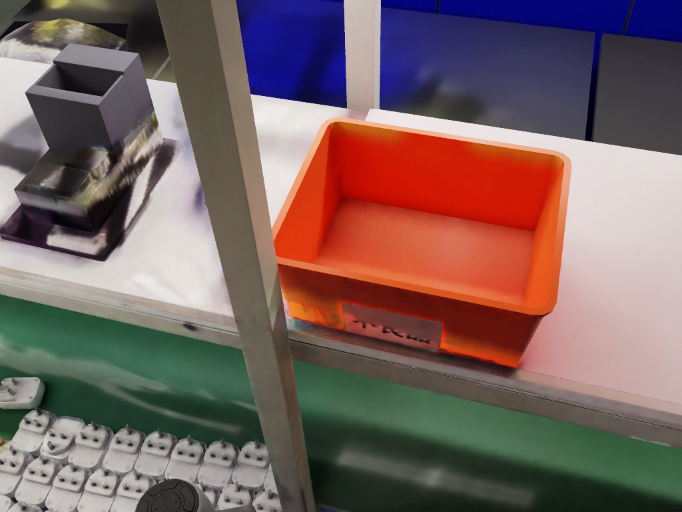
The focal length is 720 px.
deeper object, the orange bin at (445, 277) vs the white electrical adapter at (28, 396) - the white electrical adapter
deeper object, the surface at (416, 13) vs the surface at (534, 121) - the surface at (416, 13)
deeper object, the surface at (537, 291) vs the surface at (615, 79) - the surface at (615, 79)
